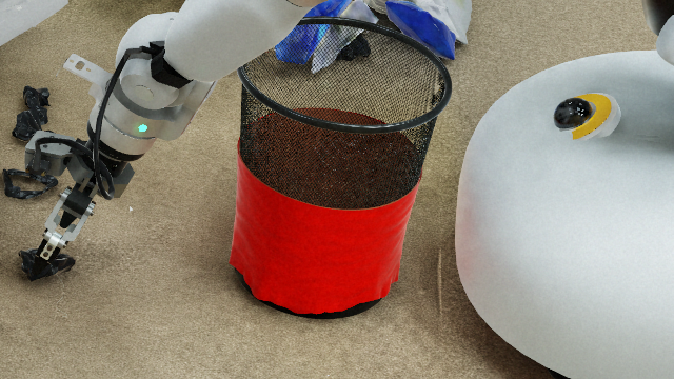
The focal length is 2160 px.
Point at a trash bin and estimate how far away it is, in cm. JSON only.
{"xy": [354, 219], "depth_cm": 232.7}
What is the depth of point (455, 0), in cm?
302.3
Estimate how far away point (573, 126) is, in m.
2.38
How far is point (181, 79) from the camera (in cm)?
218.1
